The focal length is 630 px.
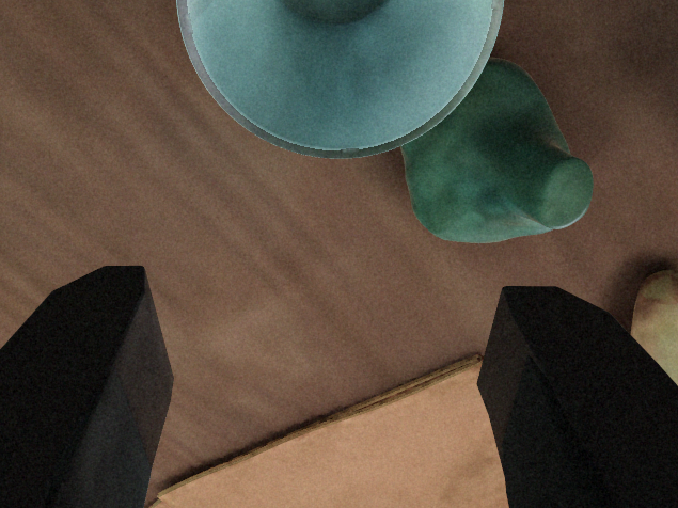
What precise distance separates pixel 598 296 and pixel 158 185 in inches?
5.90

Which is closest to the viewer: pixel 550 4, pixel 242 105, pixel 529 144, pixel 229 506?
pixel 242 105

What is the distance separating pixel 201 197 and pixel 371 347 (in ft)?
0.27

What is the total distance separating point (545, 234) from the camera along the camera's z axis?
0.664ft

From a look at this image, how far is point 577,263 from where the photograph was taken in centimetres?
20.9

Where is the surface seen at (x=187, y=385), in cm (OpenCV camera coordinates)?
(-5.7, 4.9, 23.7)

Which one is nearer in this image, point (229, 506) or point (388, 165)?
point (388, 165)

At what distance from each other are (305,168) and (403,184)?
0.03 metres

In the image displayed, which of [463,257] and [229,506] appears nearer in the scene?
[463,257]

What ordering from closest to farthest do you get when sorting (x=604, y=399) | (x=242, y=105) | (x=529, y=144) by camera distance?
(x=604, y=399) → (x=242, y=105) → (x=529, y=144)

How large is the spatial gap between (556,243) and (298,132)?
12.2 centimetres

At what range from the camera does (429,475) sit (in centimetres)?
26.0

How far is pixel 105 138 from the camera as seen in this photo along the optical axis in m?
0.18

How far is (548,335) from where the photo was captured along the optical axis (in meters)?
0.08

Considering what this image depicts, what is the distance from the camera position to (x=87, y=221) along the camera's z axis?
0.643 ft

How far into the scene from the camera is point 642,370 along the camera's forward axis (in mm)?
75

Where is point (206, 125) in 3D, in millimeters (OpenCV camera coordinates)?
(-37, -36, 179)

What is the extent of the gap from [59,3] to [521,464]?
6.00 inches

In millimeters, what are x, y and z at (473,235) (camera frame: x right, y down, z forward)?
(36, -5, 167)

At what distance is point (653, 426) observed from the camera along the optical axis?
0.07 m

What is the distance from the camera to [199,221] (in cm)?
19.7

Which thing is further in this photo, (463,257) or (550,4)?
(463,257)

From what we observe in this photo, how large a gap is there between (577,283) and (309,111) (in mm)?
132
